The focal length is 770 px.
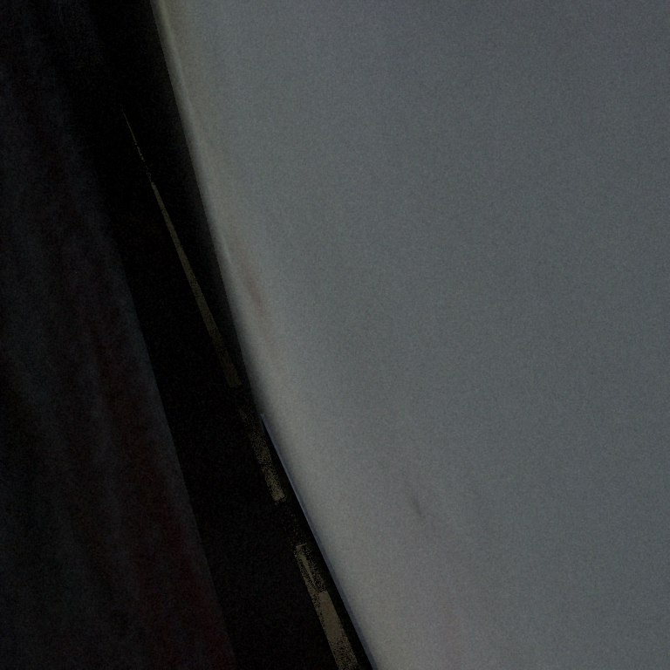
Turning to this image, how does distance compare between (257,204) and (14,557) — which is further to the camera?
(257,204)

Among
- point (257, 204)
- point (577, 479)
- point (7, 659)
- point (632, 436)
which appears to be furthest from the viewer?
point (257, 204)

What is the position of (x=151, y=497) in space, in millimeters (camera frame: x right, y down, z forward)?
(-88, 78, 368)

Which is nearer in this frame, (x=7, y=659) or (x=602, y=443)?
(x=7, y=659)

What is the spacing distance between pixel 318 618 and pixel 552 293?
0.603 metres

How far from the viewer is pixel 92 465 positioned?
8.47 inches

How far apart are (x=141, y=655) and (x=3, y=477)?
94 mm

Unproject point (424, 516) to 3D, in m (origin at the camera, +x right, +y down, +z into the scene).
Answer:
(0.034, 0.068, 0.289)

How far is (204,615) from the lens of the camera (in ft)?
1.526

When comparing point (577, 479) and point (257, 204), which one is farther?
point (257, 204)

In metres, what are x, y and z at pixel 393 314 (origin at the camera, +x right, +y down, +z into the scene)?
(0.019, -0.007, 0.245)

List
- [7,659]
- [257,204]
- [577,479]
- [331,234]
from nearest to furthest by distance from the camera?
[7,659], [577,479], [331,234], [257,204]

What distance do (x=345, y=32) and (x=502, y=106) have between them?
0.081 m

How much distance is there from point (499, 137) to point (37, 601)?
4.41 inches

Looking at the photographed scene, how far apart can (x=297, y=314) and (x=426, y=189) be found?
0.764 feet

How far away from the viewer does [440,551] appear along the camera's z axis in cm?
28.2

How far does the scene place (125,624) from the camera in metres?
0.185

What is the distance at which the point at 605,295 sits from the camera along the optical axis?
0.127 m

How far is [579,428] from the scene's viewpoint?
150 mm

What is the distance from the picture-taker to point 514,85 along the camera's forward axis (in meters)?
0.133

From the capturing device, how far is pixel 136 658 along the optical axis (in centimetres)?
18.5

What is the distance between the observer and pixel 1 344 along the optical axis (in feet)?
0.492

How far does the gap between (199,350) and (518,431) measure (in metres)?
0.882
